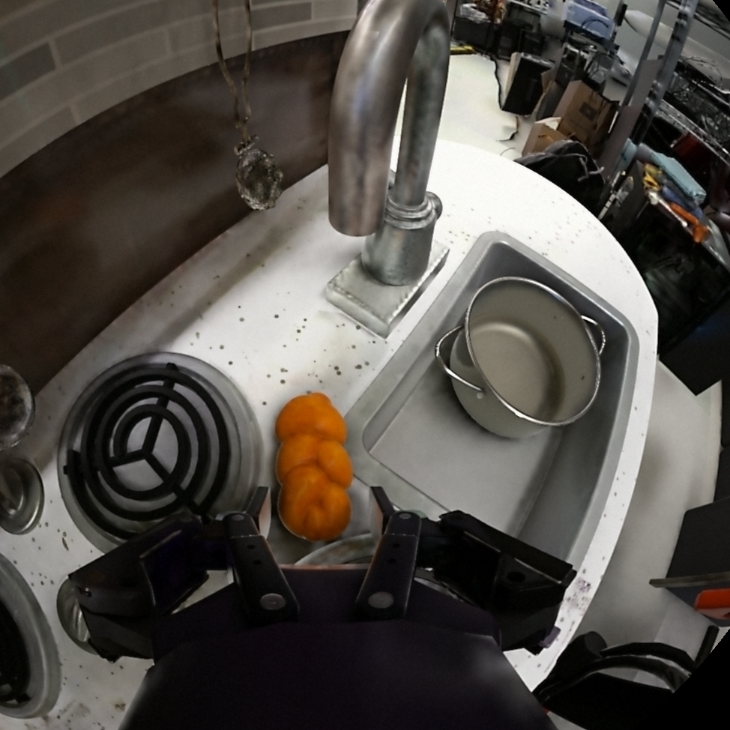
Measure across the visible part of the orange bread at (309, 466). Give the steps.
Physical size ≈ 3.8 cm
Edges: (275, 468), (351, 465)
Size in the image = √((351 - 275)² + (468 - 465)²) = 76 px
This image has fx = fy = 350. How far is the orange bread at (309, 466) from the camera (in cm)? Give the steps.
Distance = focal length × physical size / size in the image = 350 × 3.8 / 76 = 17.5 cm
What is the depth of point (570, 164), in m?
0.762
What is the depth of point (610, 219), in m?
0.706
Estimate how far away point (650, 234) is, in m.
0.725
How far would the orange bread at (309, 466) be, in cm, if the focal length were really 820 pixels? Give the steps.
Distance = focal length × physical size / size in the image = 820 × 3.8 / 76 = 41.0 cm
